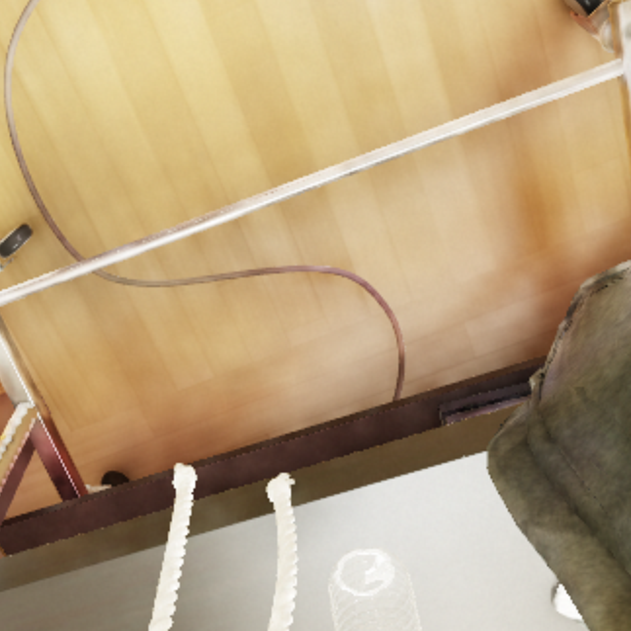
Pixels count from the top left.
Check whether the distance from the camera to the spot at pixel (x=305, y=65) exceeds 600 millimetres.
yes
Check whether the distance from the camera to the spot at pixel (x=534, y=342) exceeds 3000 millimetres.
no
Check whether the distance from the camera to the spot at pixel (x=168, y=325) exceeds 800 millimetres.
yes
Check whether the distance from the camera to the spot at pixel (x=424, y=501) exceeds 1000 millimetres.
no
Check whether the distance from the camera to the spot at pixel (x=88, y=276) exceeds 1600 millimetres.
no
